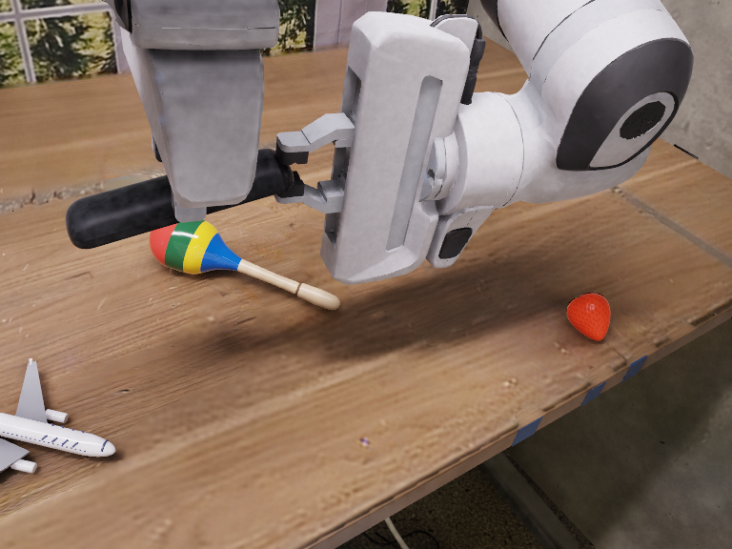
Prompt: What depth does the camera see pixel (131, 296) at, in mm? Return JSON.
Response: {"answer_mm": 632}

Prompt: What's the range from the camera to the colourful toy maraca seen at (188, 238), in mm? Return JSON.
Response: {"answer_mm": 634}

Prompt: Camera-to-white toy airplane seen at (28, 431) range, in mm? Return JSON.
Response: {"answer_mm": 482}

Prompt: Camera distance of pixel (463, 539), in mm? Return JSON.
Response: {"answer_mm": 1444}

